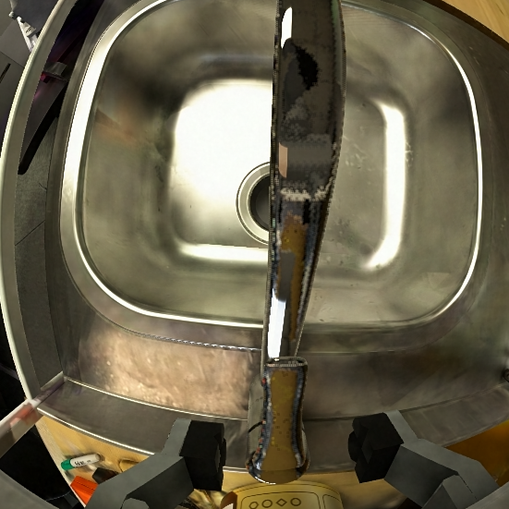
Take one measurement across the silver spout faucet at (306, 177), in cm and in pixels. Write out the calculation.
True size ≈ 2.5 cm
Endpoints: (269, 176), (336, 179)
Apparent size = sqrt((336 - 269)^2 + (179 - 176)^2) = 67 px
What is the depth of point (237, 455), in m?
0.176
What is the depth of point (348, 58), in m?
0.276
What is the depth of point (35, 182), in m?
1.075
